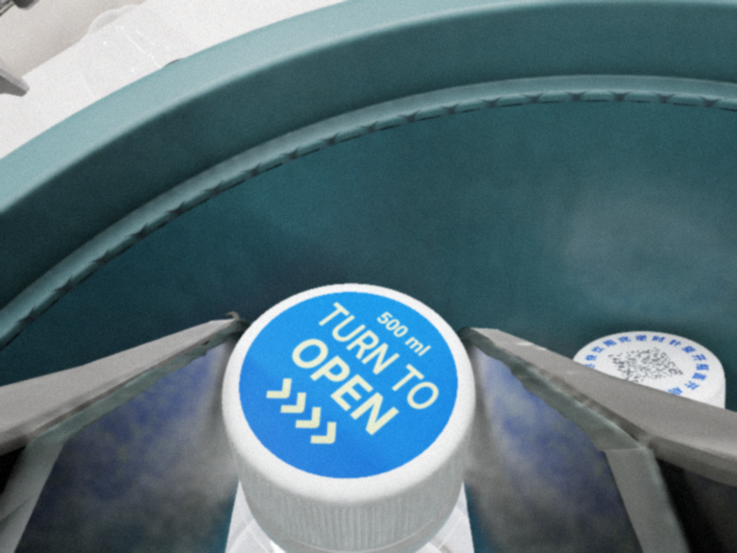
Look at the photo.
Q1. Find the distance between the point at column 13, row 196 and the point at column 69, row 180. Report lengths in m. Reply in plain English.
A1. ~0.007m

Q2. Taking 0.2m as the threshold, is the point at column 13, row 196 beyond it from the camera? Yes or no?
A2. No.

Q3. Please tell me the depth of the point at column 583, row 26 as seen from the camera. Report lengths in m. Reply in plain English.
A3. The point at column 583, row 26 sits about 0.106m away.

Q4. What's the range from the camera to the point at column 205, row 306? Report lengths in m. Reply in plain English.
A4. It's about 0.127m away.

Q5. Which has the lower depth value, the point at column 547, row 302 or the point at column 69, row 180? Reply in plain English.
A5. The point at column 69, row 180, I think.

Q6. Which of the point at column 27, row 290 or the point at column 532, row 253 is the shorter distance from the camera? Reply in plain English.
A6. The point at column 27, row 290, I think.

